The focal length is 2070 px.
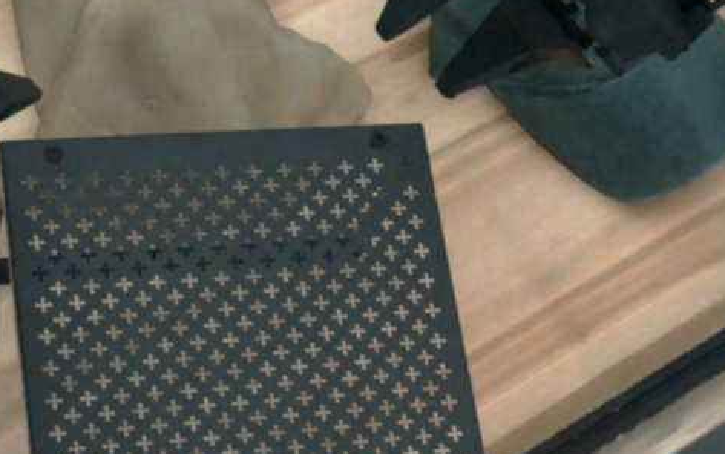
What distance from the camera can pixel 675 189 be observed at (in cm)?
122.7

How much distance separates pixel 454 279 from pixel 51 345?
298mm

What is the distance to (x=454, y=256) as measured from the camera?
120.0cm

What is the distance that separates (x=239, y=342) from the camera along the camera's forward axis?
0.998 metres

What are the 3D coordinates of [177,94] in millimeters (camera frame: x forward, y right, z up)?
(1134, -102, 73)

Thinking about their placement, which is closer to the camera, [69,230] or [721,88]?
[69,230]

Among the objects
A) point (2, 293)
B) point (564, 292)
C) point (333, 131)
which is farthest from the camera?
point (564, 292)

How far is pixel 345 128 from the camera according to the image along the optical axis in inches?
41.68

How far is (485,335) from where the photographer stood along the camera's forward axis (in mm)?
1185

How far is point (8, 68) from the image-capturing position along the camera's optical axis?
46.43 inches

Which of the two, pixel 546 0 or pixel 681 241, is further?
pixel 681 241

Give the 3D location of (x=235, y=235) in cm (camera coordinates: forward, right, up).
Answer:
(102.0, -6.3, -0.4)

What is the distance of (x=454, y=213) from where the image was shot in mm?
1211

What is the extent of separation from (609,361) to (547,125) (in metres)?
0.146

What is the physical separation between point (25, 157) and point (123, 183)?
49mm

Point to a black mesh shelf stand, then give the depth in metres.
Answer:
(48, 160), 1.011 metres

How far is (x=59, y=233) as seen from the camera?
998mm

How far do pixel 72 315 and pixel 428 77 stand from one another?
34.2 cm
